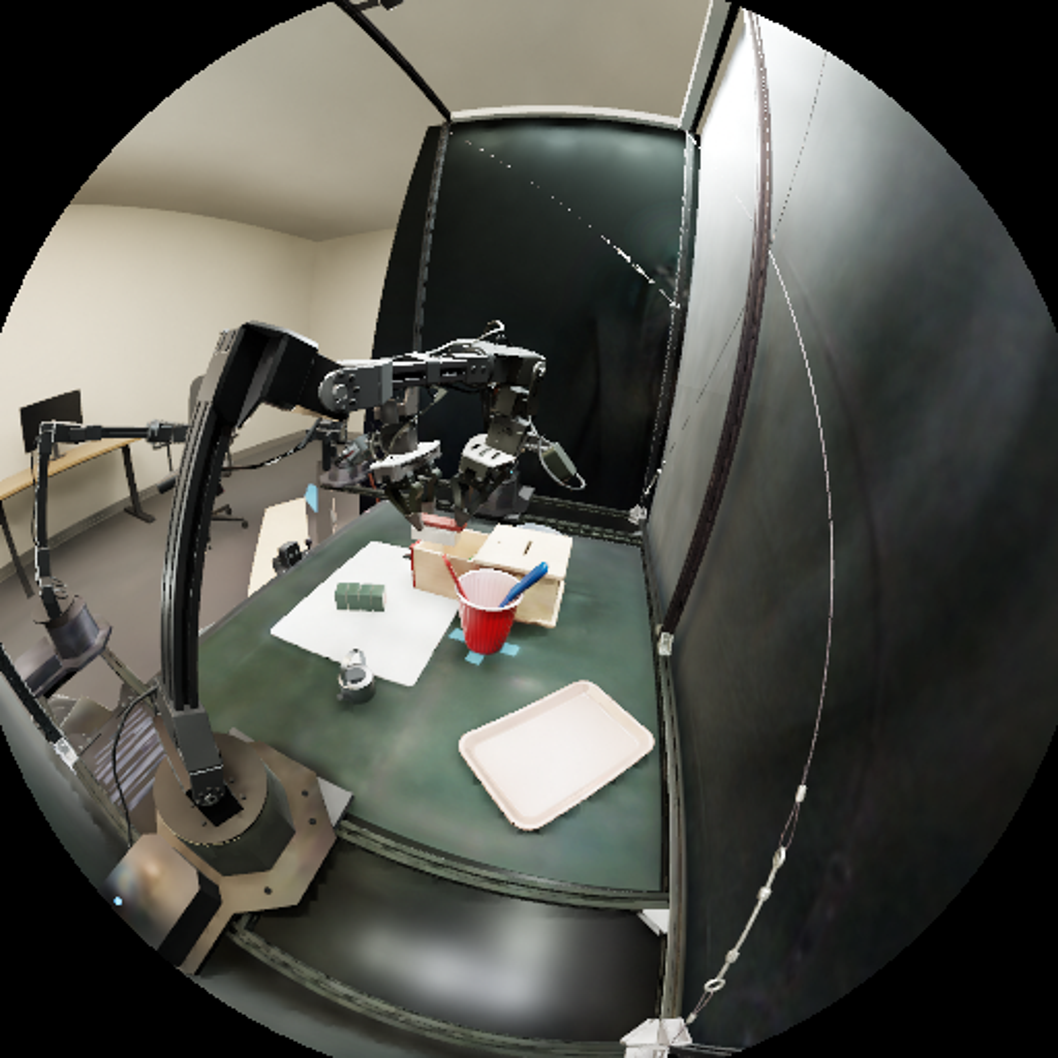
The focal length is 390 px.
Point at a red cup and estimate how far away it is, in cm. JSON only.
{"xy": [478, 620], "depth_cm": 53.2}
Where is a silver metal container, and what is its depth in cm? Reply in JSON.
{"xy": [360, 689], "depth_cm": 44.0}
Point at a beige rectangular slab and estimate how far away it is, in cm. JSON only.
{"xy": [515, 769], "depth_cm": 39.9}
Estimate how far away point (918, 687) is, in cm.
12.3
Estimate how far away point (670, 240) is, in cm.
84.4
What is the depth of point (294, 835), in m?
0.24
